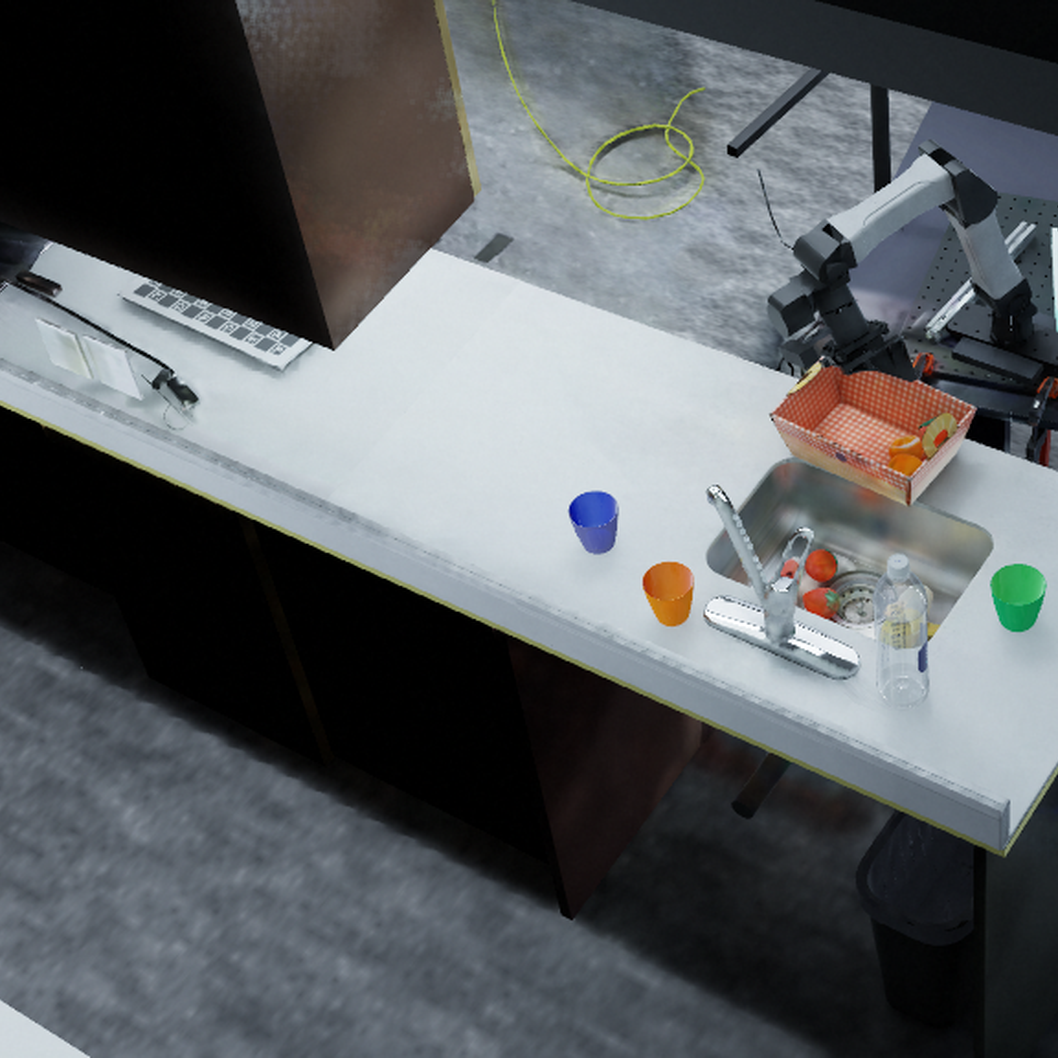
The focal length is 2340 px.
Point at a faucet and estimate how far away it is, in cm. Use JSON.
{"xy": [728, 618], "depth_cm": 349.0}
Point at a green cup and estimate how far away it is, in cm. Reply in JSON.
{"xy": [1024, 588], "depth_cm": 339.8}
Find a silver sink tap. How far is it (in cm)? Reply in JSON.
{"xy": [737, 529], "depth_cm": 345.3}
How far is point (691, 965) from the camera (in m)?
4.123
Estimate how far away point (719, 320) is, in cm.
516.7
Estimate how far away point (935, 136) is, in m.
4.223
